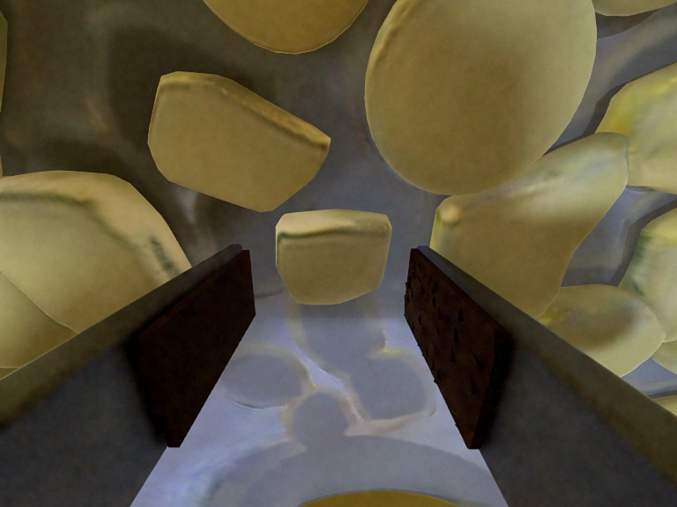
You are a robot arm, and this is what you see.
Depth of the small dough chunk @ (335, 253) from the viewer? 7.4 cm
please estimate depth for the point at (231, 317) 6.9 cm
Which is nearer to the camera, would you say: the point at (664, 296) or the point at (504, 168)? the point at (504, 168)
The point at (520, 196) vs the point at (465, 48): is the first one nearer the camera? no
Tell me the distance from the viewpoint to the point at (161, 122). 6.2 cm
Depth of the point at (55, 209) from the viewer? 6.6 cm
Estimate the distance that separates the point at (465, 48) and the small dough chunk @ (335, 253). 5.3 cm
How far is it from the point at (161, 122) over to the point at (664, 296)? 16.3 cm
